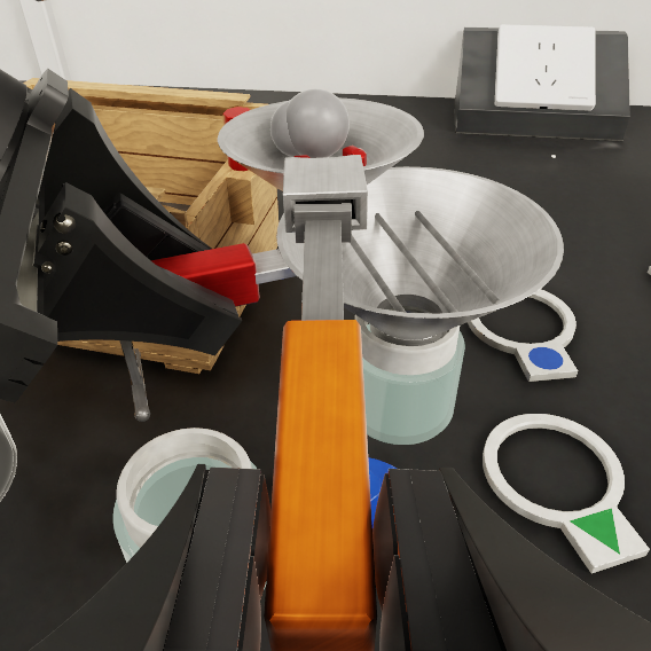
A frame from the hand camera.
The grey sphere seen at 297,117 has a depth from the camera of 23 cm.
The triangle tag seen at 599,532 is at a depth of 27 cm.
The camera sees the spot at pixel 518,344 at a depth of 35 cm.
